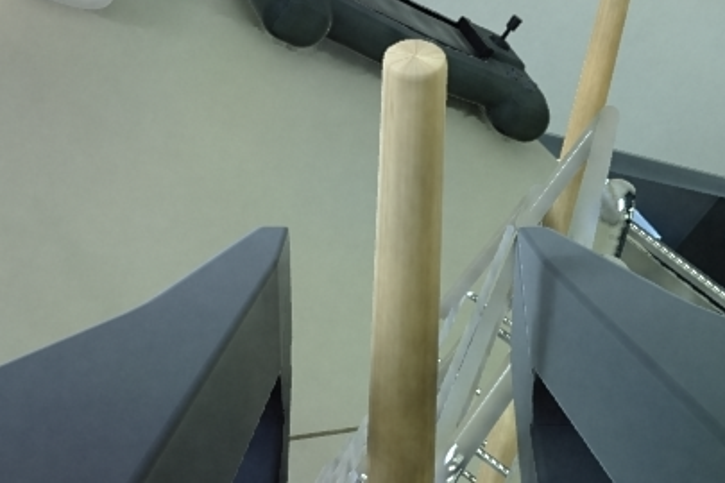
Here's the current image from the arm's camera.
To point directly at the spot at pixel (x=51, y=297), which way does the arm need to shift in the wrist camera view, upward or downward? Reply in plain English.
Shift down.
Does the spot at pixel (x=51, y=297) lie left or right of the jaws? Reply in plain English.
Confirmed: left.
Measured only along the gripper's pointing direction, how far away from the fingertips is the spot at pixel (x=51, y=297)? Answer in cm. Round it. Reply in plain English.
About 26 centimeters.
